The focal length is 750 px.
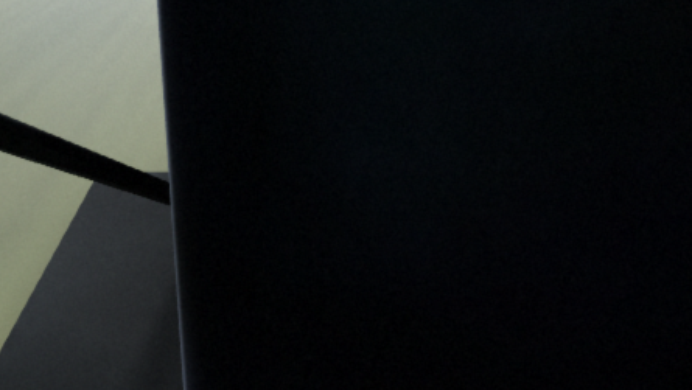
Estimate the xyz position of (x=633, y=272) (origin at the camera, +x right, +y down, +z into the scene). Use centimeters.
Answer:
(3.3, 0.9, 9.0)

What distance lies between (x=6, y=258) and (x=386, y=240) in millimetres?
151

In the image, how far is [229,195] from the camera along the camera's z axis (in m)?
0.079

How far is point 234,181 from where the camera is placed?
0.078 meters

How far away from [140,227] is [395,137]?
115 mm

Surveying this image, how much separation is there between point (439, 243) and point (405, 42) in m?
0.022

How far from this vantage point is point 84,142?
11.08 inches

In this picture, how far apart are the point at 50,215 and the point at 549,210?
178mm

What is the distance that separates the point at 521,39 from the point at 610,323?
3.7cm

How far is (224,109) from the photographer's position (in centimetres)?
7.5

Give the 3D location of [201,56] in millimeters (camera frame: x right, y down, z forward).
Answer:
(-14, -14, 74)

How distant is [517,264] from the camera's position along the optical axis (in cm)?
8.7

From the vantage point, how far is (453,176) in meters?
0.081

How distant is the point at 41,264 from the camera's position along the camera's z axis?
0.195 meters

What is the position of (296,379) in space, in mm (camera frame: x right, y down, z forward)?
(-6, 22, 88)

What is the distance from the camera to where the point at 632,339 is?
0.094m

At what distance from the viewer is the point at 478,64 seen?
77 mm
